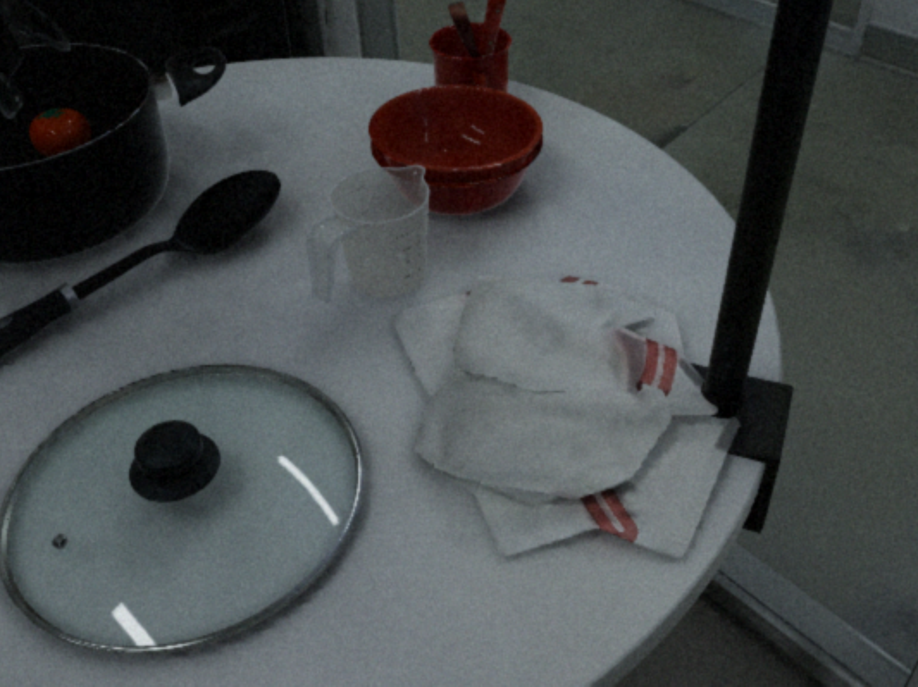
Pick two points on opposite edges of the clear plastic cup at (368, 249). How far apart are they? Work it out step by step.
Physical size: about 10.7 cm
Edge pixels: (365, 170), (371, 296)
Size in the image = sqrt((371 - 365)^2 + (296 - 170)^2) = 126 px
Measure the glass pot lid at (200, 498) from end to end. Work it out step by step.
Physical size: about 24.3 cm
Edge pixels: (8, 595), (351, 424)
Size in the image = sqrt((351 - 8)^2 + (595 - 424)^2) = 383 px
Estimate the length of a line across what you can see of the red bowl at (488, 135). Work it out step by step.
Physical size: about 16.0 cm
Edge pixels: (368, 133), (542, 133)
Size in the image = 542 - 368 = 174 px
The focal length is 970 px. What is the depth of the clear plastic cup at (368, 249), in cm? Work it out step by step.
Depth = focal length * physical size / size in the image = 970 * 10.7 / 126 = 82.4 cm
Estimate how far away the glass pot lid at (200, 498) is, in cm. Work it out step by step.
Depth = focal length * physical size / size in the image = 970 * 24.3 / 383 = 61.5 cm
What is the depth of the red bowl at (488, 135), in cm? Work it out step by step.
Depth = focal length * physical size / size in the image = 970 * 16.0 / 174 = 89.2 cm
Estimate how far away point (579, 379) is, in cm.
69.5
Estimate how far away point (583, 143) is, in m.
1.007
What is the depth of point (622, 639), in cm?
58.2
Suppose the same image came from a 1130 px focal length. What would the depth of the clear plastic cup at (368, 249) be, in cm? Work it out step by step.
Depth = focal length * physical size / size in the image = 1130 * 10.7 / 126 = 96.0 cm
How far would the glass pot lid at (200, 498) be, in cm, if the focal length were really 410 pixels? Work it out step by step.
Depth = focal length * physical size / size in the image = 410 * 24.3 / 383 = 26.0 cm
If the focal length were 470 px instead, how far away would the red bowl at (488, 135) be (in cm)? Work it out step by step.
Depth = focal length * physical size / size in the image = 470 * 16.0 / 174 = 43.2 cm
